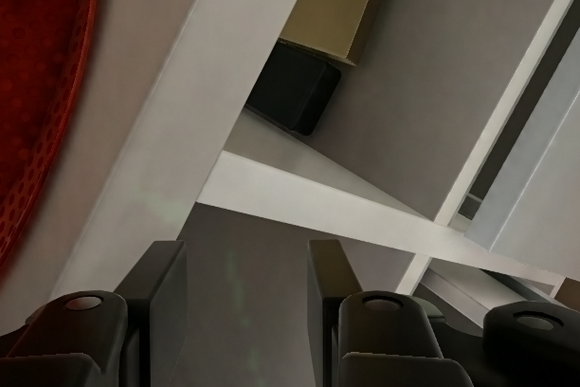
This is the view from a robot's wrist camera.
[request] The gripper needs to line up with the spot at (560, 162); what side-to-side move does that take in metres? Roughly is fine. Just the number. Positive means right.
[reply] +0.19
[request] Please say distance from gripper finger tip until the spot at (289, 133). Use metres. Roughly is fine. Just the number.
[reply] 0.28
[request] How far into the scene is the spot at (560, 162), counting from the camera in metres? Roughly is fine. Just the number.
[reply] 0.30
